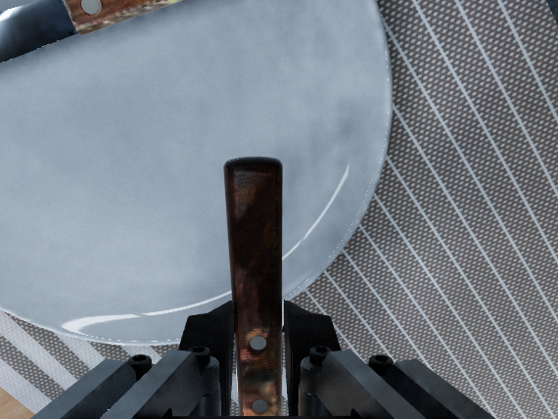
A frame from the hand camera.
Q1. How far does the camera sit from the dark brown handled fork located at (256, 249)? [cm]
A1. About 16.9 centimeters

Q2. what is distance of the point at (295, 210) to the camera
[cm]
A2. About 22.7 centimeters

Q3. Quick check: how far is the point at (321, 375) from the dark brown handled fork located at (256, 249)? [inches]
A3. About 2.4 inches

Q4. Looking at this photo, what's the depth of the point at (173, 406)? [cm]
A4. About 10.1 centimeters

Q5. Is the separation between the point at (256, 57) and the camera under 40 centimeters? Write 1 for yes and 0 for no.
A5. 1

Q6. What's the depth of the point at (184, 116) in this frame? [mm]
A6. About 211 millimeters

